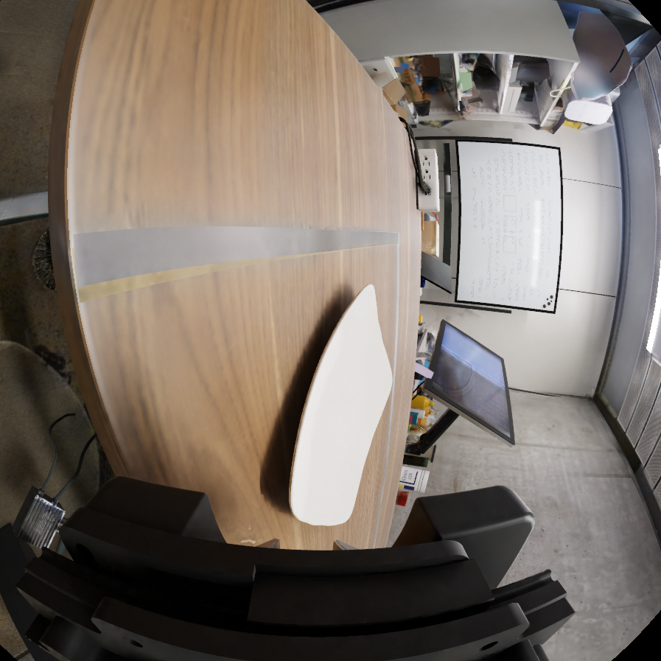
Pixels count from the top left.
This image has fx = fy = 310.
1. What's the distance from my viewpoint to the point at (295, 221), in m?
0.190
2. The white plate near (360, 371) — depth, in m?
0.333
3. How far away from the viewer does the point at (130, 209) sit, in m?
0.087
